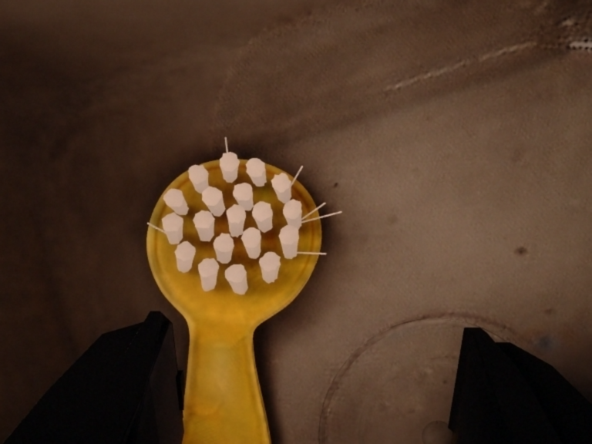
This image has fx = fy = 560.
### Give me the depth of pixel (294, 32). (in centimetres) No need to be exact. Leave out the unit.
14

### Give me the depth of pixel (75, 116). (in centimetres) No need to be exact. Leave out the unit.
14

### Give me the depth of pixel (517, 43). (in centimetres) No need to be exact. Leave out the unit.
14

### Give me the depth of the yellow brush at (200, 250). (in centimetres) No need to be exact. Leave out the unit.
13

